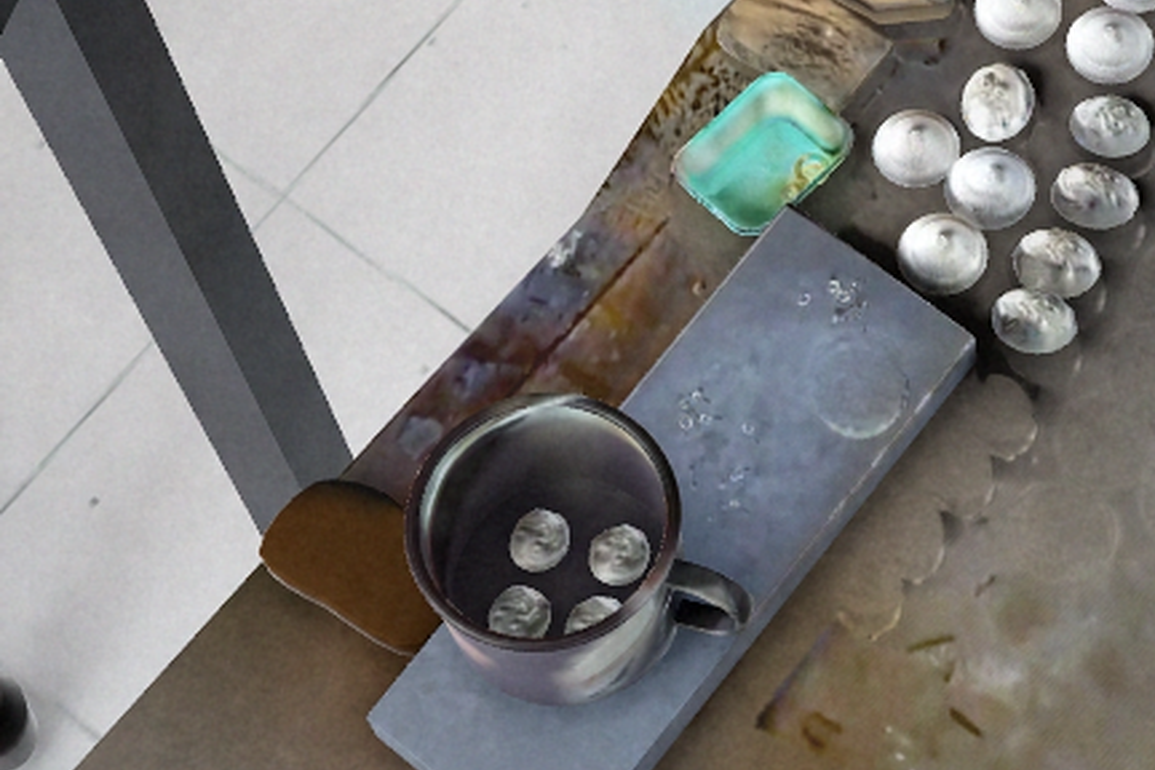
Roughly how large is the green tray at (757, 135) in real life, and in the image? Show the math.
Actual span ≈ 5.1 cm
Opposite edges: (708, 208), (817, 99)
Span in pixels = √((817 − 708)² + (208 − 99)²) = 154 px
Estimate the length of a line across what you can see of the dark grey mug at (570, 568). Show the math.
Actual span ≈ 9.7 cm
Opposite edges: (475, 411), (638, 679)
Span in pixels = √((638 − 475)² + (679 − 411)²) = 314 px
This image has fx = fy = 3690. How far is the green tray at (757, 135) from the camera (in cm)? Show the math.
Distance from the camera = focal length × actual span / span in pixels = 3690 × 5.1 / 154 = 122.2 cm
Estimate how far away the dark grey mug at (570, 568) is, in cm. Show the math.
Distance from the camera = focal length × actual span / span in pixels = 3690 × 9.7 / 314 = 114.0 cm
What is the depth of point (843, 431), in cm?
116.2
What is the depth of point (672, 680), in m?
1.130
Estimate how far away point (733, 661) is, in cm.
114.6
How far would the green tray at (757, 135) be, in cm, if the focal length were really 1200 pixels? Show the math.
Distance from the camera = focal length × actual span / span in pixels = 1200 × 5.1 / 154 = 39.7 cm
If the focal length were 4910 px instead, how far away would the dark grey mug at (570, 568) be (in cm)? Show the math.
Distance from the camera = focal length × actual span / span in pixels = 4910 × 9.7 / 314 = 151.7 cm
